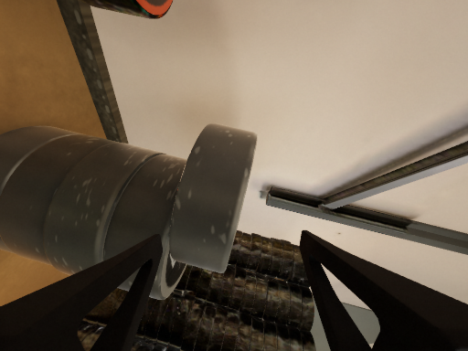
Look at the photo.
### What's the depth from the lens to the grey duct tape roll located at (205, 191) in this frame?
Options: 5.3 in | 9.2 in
5.3 in

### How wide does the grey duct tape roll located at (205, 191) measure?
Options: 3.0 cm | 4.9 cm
4.9 cm

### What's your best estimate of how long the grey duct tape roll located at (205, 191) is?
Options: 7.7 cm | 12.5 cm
12.5 cm

